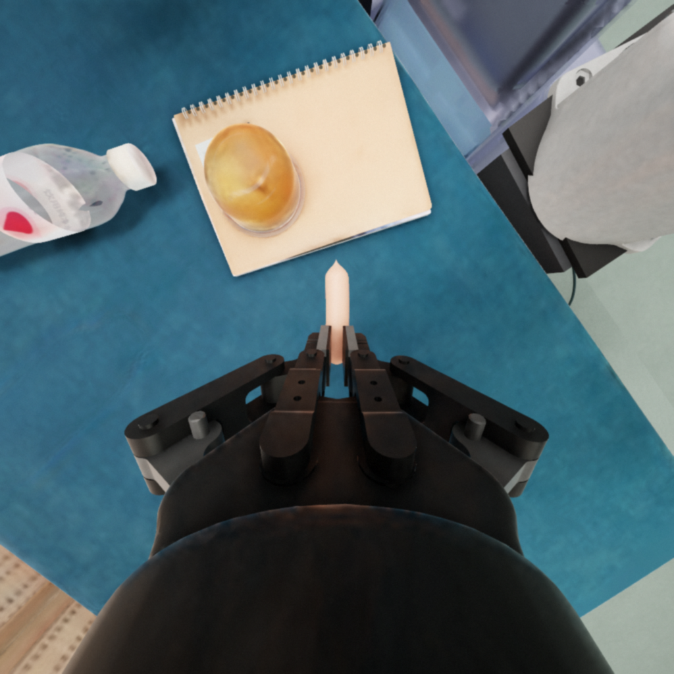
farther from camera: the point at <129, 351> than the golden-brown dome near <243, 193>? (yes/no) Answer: Yes
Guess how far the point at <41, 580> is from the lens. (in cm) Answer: 48.2
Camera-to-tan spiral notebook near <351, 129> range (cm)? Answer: 23.2
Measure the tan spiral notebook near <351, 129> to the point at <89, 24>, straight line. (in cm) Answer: 25.1
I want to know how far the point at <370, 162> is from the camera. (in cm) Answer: 23.7
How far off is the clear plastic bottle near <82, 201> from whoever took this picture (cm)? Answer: 20.4
